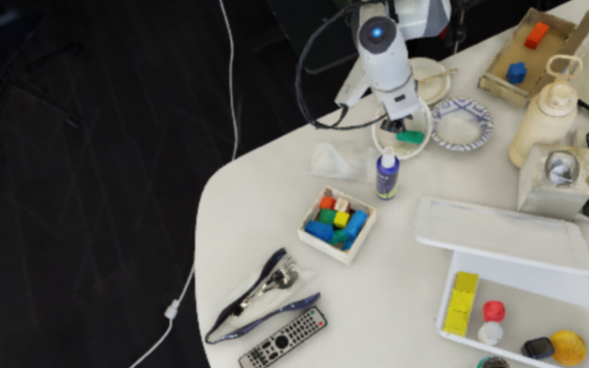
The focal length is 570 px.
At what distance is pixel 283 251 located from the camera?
1314 mm

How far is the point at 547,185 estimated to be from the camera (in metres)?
1.199

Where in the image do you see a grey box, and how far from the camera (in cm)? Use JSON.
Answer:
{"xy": [564, 184], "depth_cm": 119.7}

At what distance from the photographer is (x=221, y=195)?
141.9 cm

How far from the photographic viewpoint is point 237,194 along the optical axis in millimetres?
1416

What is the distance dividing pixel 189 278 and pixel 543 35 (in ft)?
4.543

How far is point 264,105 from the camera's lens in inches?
96.65

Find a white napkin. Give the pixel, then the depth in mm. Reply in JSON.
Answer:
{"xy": [349, 159], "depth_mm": 1405}

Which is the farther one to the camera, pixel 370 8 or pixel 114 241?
pixel 114 241

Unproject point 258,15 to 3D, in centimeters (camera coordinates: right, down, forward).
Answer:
(-17.2, -78.7, 269.4)

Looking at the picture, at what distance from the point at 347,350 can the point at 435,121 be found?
59.8 cm

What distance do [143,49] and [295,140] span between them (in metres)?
1.506

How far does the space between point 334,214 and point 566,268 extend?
47.6 cm

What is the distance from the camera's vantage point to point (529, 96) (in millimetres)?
1394

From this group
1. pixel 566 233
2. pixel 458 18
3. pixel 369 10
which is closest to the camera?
pixel 369 10

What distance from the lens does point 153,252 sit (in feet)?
7.188

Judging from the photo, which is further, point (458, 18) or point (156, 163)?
point (156, 163)

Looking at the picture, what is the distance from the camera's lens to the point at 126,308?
2.096m

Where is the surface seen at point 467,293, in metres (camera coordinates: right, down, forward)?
(0.358, 0.228, 1.208)

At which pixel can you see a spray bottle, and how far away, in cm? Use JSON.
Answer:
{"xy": [389, 186], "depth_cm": 129.7}
